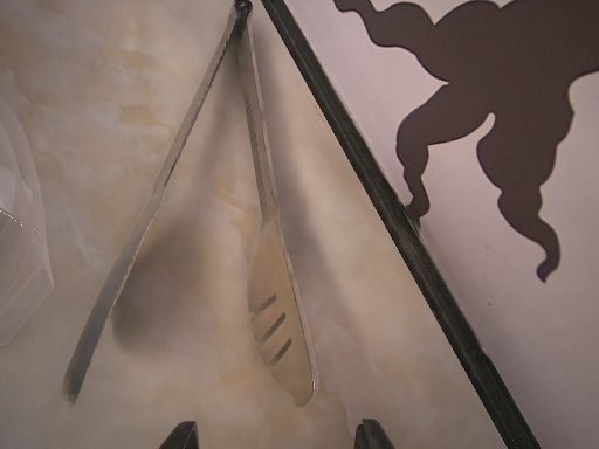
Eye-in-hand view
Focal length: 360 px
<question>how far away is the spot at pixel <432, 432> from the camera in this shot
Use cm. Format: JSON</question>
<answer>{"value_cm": 20.5}</answer>
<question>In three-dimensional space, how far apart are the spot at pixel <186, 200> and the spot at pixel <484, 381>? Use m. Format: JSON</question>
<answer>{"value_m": 0.243}</answer>
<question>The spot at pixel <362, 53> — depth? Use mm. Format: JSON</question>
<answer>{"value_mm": 268}</answer>
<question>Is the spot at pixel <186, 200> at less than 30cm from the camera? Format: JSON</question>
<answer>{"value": true}</answer>
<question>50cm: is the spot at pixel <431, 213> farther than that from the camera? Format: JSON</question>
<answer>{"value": false}</answer>
